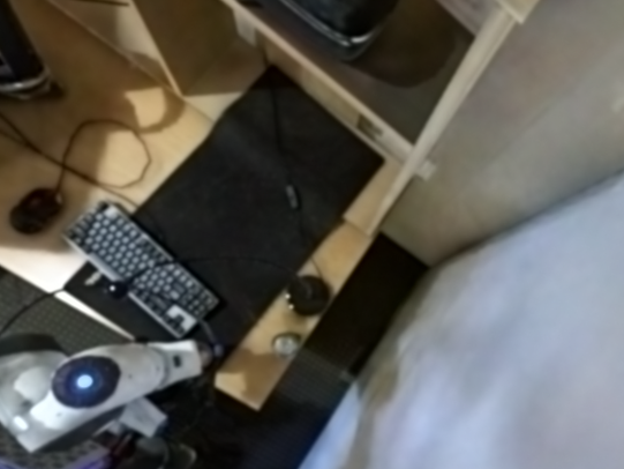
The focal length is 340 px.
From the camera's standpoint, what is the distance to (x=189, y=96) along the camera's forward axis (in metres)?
1.119

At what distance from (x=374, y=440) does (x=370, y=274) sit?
996 millimetres

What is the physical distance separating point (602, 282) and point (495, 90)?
0.455 metres

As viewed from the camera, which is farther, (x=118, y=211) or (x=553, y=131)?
(x=118, y=211)

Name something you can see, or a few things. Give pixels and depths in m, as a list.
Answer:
- black desk lamp (312,295): 0.963 m
- black computer mouse (22,217): 1.005 m
- black desk mat (200,207): 1.050 m

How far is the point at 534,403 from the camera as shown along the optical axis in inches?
15.76

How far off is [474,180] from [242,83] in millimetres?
689

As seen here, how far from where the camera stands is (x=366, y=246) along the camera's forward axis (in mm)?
1023

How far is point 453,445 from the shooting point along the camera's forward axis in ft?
1.688

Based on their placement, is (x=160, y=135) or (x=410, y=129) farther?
(x=160, y=135)

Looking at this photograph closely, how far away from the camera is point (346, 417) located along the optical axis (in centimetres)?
130.3

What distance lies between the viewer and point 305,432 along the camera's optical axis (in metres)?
1.561

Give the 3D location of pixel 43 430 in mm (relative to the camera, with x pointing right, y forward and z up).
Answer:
(-333, 508, -270)

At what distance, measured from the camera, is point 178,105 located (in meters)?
1.130

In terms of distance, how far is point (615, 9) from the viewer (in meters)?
0.482

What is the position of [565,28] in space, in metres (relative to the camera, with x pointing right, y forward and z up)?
(0.417, 0.547, 0.318)

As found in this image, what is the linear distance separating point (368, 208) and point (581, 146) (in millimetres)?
552

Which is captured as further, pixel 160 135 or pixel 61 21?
pixel 61 21
